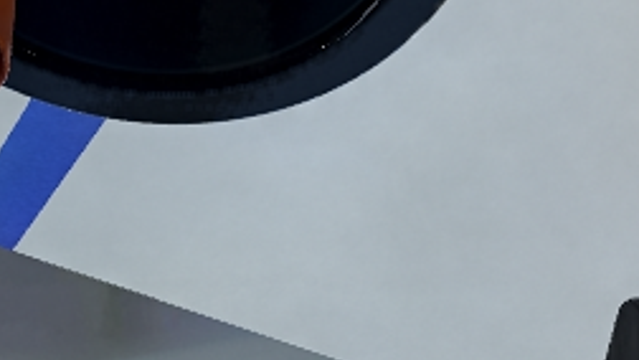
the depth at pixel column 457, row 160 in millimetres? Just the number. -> 334
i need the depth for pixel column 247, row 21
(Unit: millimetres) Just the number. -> 181
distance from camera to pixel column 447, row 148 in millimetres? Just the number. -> 329
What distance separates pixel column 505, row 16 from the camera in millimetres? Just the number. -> 287
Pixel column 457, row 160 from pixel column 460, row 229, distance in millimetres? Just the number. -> 37
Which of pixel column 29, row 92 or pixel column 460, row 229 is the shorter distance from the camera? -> pixel column 29, row 92
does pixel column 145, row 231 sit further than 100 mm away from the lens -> Yes.
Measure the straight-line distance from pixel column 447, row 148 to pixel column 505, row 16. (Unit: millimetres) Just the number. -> 56
